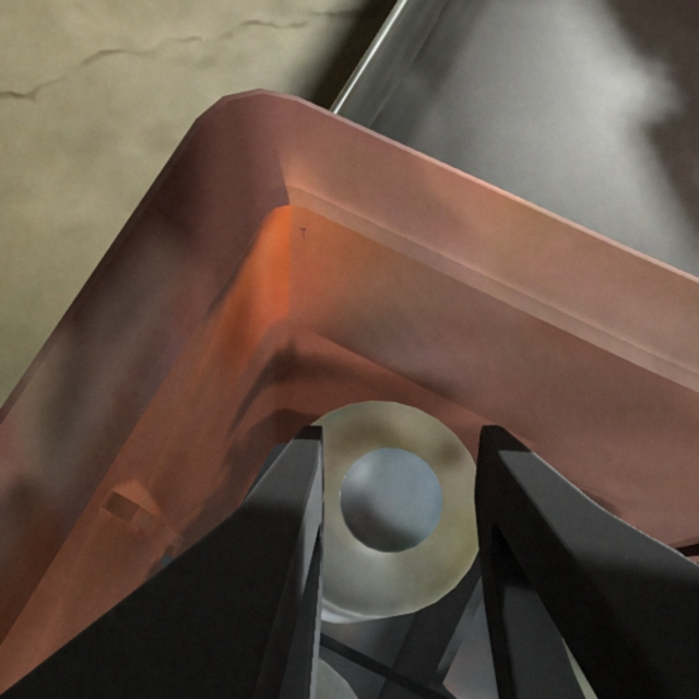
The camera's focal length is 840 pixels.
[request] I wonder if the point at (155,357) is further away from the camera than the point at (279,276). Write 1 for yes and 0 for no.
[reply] 0
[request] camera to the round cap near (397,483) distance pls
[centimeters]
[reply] 12.8
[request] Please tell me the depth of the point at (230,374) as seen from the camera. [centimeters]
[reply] 13.6
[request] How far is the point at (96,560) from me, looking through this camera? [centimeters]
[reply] 11.3
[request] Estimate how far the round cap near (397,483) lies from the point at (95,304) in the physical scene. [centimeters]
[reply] 5.2
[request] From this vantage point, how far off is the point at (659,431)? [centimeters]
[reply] 11.9
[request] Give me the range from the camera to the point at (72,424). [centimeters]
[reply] 9.9
